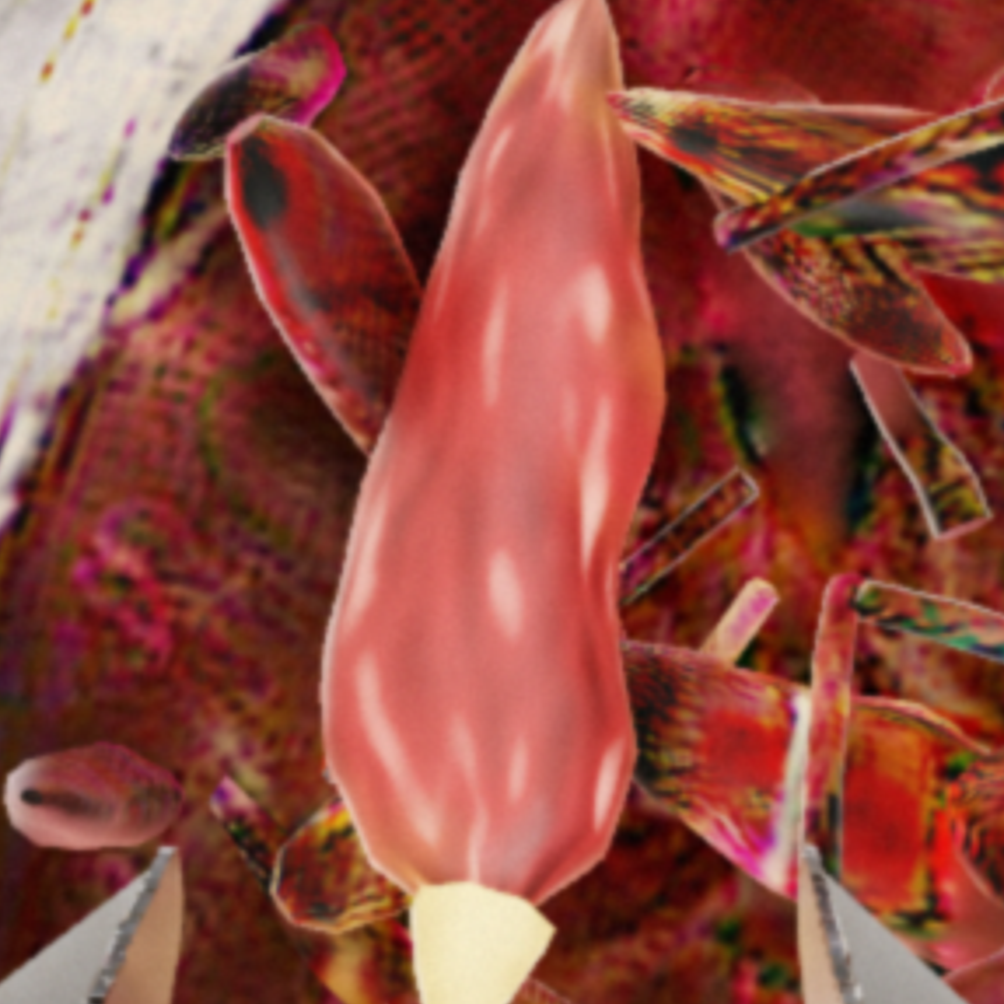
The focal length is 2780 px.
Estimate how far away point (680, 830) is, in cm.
24.2
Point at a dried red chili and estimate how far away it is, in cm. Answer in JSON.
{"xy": [474, 732], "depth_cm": 20.0}
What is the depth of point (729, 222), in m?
0.23
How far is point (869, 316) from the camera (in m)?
0.22
